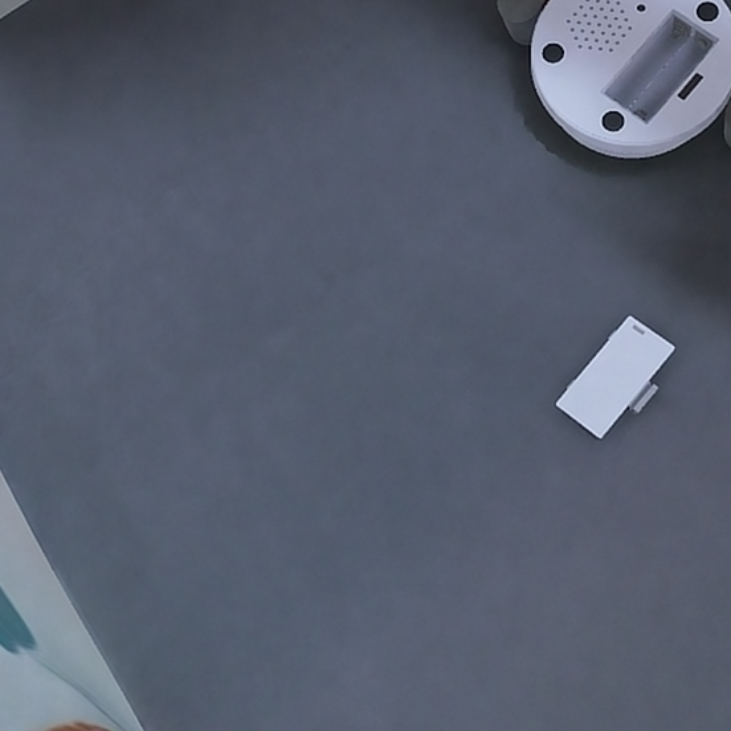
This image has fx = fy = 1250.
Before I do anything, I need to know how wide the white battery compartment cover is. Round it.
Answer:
Something like 3 cm.
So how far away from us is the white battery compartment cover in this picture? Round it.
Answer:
That's 53 cm.
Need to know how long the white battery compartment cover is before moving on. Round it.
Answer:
I'd put the white battery compartment cover at 5 cm.
